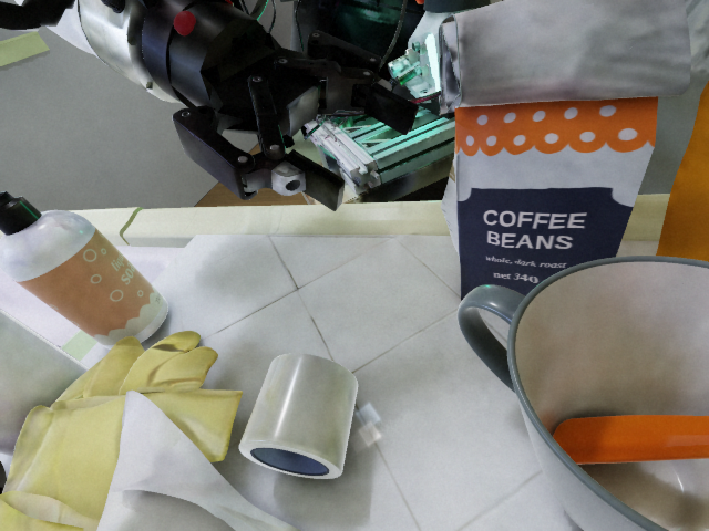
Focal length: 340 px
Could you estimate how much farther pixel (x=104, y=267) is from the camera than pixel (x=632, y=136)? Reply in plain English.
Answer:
Depth-wise, pixel (x=104, y=267) exceeds pixel (x=632, y=136) by 13.3 centimeters.
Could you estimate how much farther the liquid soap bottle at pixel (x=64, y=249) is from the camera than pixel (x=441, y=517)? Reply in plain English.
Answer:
Depth-wise, the liquid soap bottle at pixel (x=64, y=249) exceeds pixel (x=441, y=517) by 8.6 centimeters.
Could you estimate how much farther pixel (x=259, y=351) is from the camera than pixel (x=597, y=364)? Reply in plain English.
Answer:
Depth-wise, pixel (x=259, y=351) exceeds pixel (x=597, y=364) by 11.8 centimeters.
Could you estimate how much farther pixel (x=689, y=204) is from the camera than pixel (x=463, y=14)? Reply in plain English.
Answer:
Depth-wise, pixel (x=689, y=204) exceeds pixel (x=463, y=14) by 2.8 centimeters.
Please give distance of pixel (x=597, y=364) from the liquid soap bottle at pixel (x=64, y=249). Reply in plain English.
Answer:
Taking depth into account, pixel (x=597, y=364) and the liquid soap bottle at pixel (x=64, y=249) are 35.4 centimeters apart.
